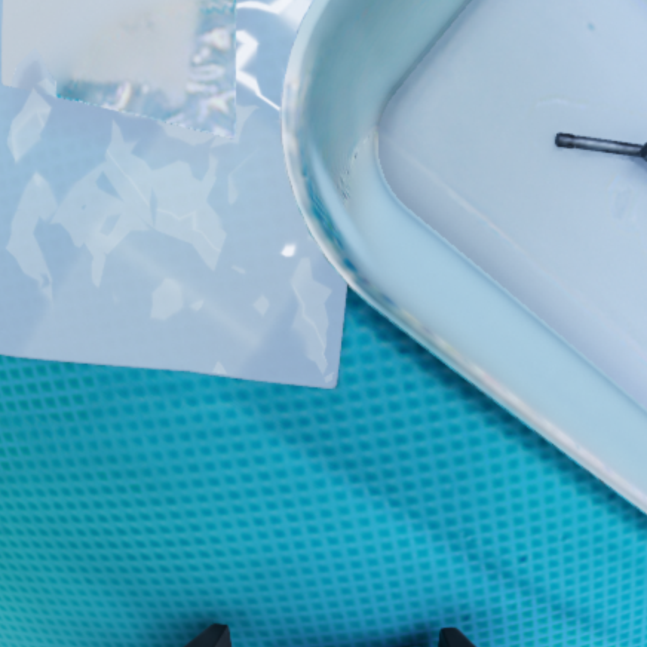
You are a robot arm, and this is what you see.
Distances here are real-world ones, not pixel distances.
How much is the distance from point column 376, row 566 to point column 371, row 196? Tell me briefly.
The distance is about 2.8 in.
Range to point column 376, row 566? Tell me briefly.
Depth: 4.2 in.
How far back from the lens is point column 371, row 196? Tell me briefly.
Maybe 3.0 in.
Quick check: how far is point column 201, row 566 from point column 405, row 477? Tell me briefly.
Roughly 1.7 in.
